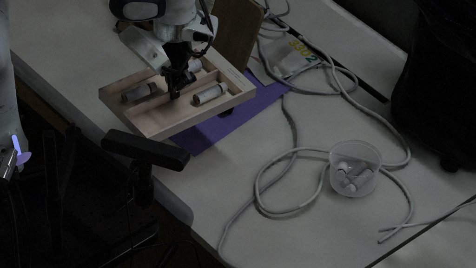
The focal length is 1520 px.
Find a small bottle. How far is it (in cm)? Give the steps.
Pixel: (208, 93)
Opposite edges: (193, 100), (226, 85)
Size in pixels = sqrt((226 - 193)**2 + (100 - 85)**2) = 36 px
Real size ~ 8.0 cm
Distance = focal length * real size / size in pixels = 1520 * 8.0 / 36 = 337.8 cm
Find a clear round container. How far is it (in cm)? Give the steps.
Pixel: (353, 189)
Opposite edges: (355, 139), (355, 197)
Size in pixels = 197 - 139 = 58 px
Real size ~ 12.9 cm
Distance = focal length * real size / size in pixels = 1520 * 12.9 / 58 = 338.1 cm
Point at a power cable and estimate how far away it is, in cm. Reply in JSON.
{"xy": [287, 28], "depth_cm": 363.6}
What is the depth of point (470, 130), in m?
3.289
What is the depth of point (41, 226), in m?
3.136
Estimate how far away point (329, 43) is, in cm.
364.7
